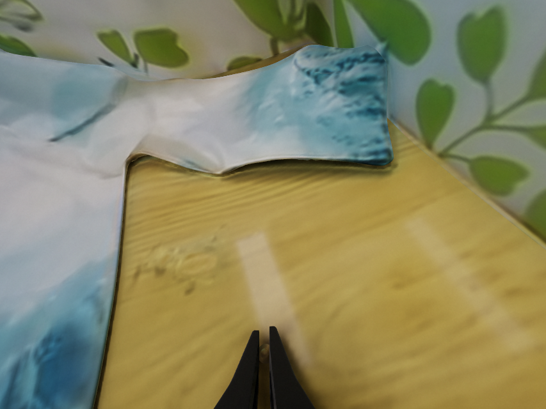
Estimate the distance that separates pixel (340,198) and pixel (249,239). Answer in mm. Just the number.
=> 77
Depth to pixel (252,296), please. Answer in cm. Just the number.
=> 12.5
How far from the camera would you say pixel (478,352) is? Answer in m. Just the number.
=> 0.103
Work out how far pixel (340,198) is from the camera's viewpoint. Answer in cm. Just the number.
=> 15.7
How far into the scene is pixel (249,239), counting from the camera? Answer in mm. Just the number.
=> 146
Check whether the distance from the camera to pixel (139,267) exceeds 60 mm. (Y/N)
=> Y.
